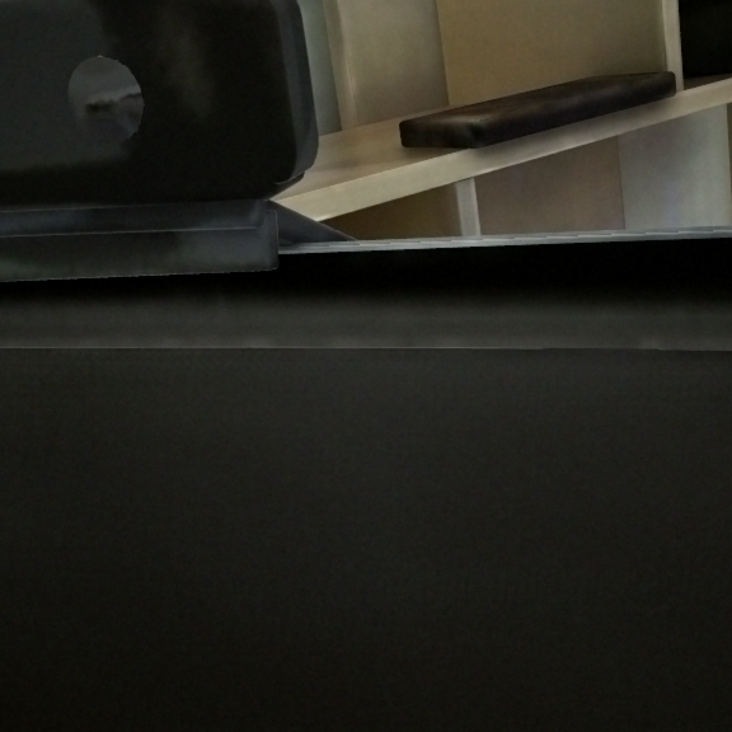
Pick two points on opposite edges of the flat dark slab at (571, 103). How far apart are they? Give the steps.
Real size ≈ 19.0 cm
Edge pixels: (401, 143), (676, 79)
Apparent size = √((676 - 401)² + (143 - 79)²) = 282 px
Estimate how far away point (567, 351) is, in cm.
16.9
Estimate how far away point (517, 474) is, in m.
0.177
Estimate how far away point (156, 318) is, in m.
0.199
